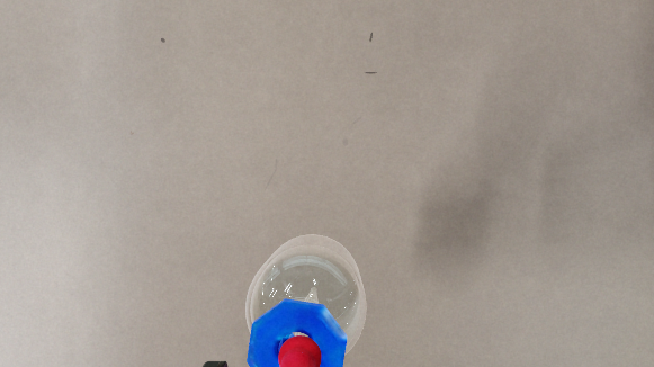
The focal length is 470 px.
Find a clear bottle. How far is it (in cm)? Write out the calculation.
Position in the image: (333, 307)
Endpoints: (245, 310), (364, 319)
Span in pixels = sqrt((364 - 245)**2 + (319 - 310)**2) = 119 px
True span ~ 5.4 cm
Distance = focal length * true span / span in pixels = 470 * 5.4 / 119 = 21.3 cm
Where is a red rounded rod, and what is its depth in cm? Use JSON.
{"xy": [303, 359], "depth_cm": 16.0}
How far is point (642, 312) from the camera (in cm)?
27.8
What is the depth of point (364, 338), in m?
0.282
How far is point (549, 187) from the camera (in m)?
0.273
